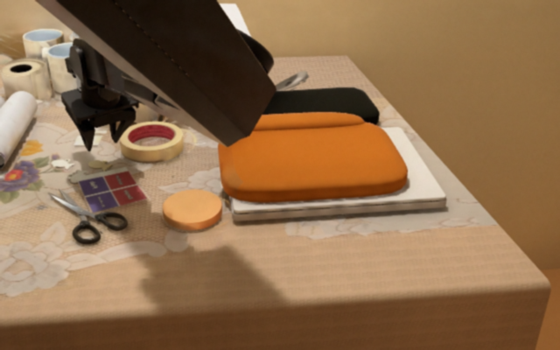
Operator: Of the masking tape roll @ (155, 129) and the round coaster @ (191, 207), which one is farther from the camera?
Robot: the masking tape roll
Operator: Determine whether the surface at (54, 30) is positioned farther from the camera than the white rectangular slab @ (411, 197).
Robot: yes
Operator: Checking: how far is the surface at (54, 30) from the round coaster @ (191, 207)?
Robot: 654 millimeters
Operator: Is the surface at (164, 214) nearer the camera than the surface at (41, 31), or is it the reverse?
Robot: the surface at (164, 214)
